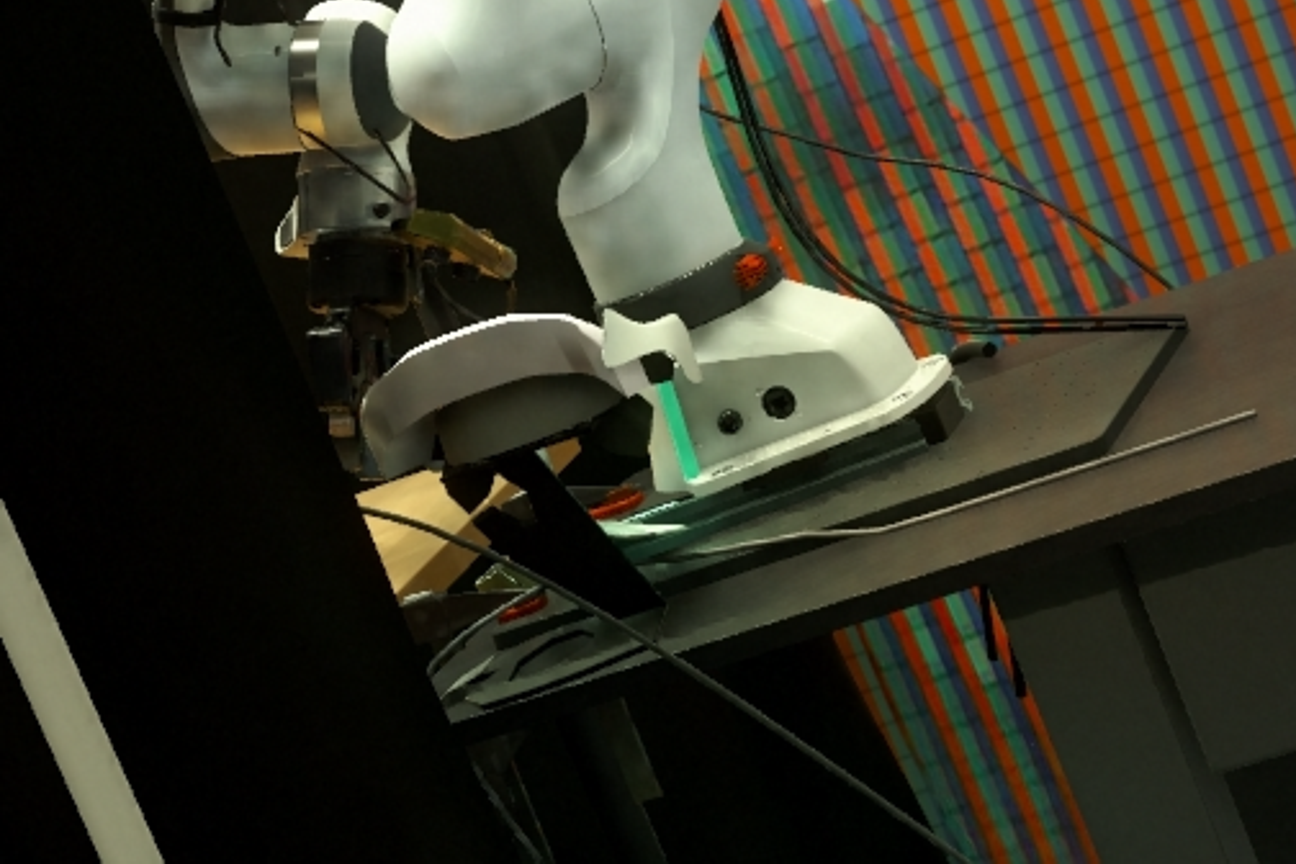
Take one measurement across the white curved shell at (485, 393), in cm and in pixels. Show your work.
Actual size: about 22.9 cm
Endpoints: (362, 405), (701, 374)
Size in the image = sqrt((701 - 362)^2 + (405 - 374)^2) = 340 px
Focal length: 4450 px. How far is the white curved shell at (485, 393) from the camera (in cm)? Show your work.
Distance from the camera = focal length * actual size / size in the image = 4450 * 22.9 / 340 = 299.7 cm
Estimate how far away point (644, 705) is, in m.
3.917
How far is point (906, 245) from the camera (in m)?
3.865
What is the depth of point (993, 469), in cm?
290.1
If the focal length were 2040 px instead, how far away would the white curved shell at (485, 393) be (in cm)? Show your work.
Distance from the camera = focal length * actual size / size in the image = 2040 * 22.9 / 340 = 137.4 cm
